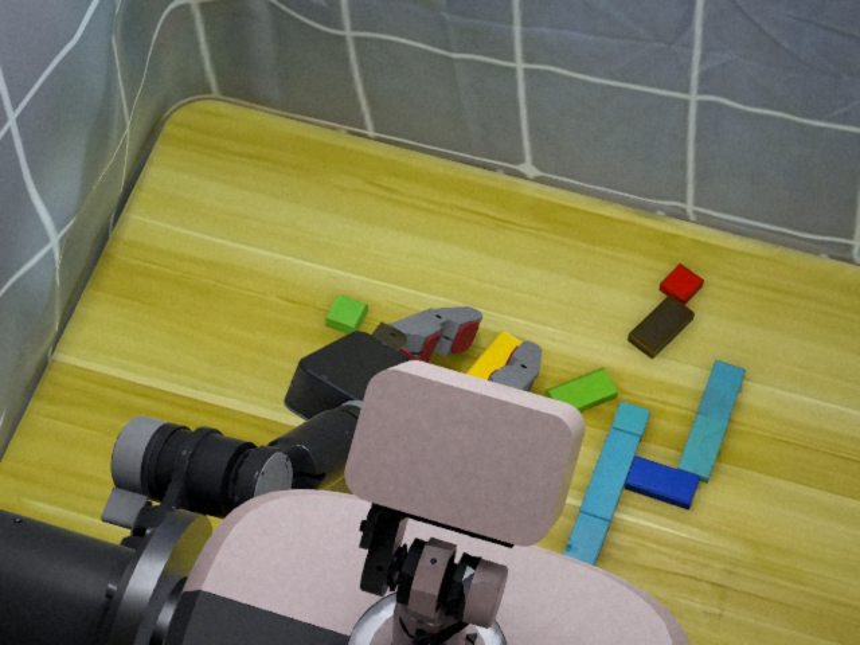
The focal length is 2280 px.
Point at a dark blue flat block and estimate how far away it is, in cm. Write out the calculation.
Location: (675, 483)
Opposite edges: (628, 471), (694, 493)
Apparent span = sqrt((694 - 628)**2 + (493 - 471)**2) = 70 px
Physical span ~ 5.9 cm
Distance from the camera = focal length * physical span / apparent span = 2280 * 5.9 / 70 = 192.2 cm
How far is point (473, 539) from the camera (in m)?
1.318
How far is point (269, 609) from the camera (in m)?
1.290
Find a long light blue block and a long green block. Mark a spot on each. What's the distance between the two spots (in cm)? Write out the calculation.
Long light blue block: pixel (608, 497), depth ~ 196.5 cm
Long green block: pixel (583, 387), depth ~ 202.3 cm
Offset across the image ~ 9.5 cm
Depth offset = 202.3 - 196.5 = 5.8 cm
Straight-line distance = sqrt(offset across the image**2 + depth offset**2) = sqrt(9.5**2 + 5.8**2) = 11.1 cm
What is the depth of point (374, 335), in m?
1.899
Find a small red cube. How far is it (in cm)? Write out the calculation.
Location: (681, 276)
Opposite edges: (667, 274), (694, 294)
Apparent span = sqrt((694 - 667)**2 + (294 - 274)**2) = 34 px
Physical span ~ 3.1 cm
Distance from the camera = focal length * physical span / apparent span = 2280 * 3.1 / 34 = 207.9 cm
